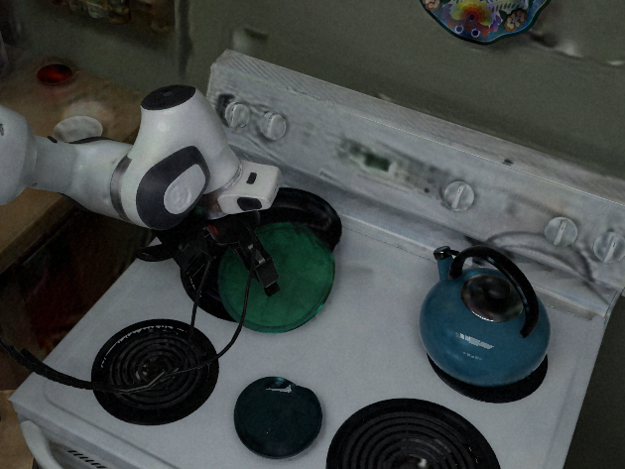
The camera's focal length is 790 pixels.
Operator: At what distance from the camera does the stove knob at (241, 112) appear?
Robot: approx. 4.4 feet
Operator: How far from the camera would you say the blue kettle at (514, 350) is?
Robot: approx. 3.7 feet
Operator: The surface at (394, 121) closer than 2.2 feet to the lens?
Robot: no
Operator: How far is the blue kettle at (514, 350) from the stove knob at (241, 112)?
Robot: approx. 1.9 feet
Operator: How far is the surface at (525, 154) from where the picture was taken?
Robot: approx. 4.0 feet
